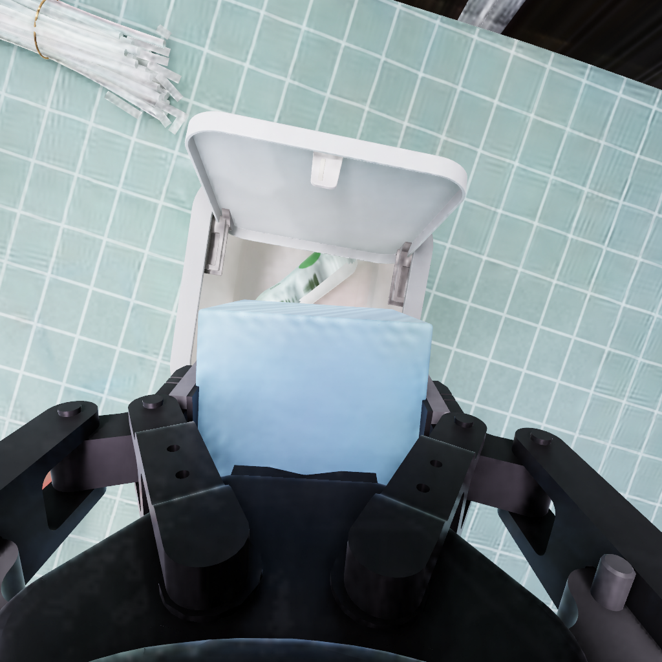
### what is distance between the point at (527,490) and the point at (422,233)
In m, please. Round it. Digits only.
0.15

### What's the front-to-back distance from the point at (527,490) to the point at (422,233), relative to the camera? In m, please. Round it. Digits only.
0.12

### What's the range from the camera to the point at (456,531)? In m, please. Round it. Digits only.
0.09

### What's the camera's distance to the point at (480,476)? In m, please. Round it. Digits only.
0.11

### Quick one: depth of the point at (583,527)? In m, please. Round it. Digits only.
0.08

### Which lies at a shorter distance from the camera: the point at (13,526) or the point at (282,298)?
point at (13,526)

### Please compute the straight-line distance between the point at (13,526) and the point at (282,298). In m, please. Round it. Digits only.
0.29

